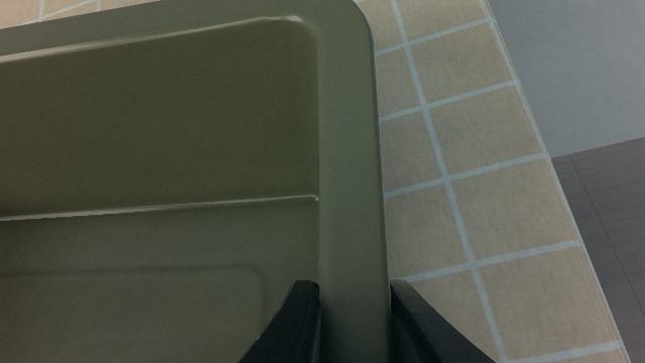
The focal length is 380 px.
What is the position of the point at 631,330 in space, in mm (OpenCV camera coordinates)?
(622, 299, 766)

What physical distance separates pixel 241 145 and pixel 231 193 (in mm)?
38

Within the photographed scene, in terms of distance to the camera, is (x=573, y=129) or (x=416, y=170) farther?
(x=573, y=129)

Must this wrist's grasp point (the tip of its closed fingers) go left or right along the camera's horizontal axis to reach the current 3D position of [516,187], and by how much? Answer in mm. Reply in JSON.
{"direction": "right", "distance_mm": 84}

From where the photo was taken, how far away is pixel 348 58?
0.102 metres

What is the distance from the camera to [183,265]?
0.185 metres

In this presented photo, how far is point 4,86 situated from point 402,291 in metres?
0.159

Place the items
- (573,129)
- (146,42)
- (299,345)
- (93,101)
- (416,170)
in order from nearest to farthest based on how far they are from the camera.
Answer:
(299,345), (146,42), (93,101), (416,170), (573,129)

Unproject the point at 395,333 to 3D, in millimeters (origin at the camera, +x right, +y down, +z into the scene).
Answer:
(15, 31, 78)

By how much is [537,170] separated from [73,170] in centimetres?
22.1

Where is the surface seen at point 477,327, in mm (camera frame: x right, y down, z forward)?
(66, 62, 162)

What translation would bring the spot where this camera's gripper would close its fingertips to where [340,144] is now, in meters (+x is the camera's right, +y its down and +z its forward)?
(-0.003, -0.042, -0.004)

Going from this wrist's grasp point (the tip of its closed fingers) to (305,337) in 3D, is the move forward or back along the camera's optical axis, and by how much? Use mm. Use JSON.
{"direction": "back", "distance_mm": 30}

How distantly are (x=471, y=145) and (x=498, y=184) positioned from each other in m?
0.023

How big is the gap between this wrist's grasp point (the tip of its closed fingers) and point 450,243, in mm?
95

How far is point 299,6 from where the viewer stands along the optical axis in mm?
112

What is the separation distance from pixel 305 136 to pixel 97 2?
237 millimetres

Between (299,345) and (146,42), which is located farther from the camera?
(146,42)

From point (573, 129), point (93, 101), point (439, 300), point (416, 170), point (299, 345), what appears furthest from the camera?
point (573, 129)

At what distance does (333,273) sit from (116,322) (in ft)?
0.485

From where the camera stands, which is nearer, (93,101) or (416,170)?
(93,101)

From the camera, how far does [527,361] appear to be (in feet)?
0.508

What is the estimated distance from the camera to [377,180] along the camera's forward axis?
0.290ft

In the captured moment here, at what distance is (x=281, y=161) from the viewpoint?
0.552 ft

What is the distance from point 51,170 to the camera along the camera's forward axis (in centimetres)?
18.3

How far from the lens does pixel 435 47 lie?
0.213 metres

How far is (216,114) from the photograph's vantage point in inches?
5.80
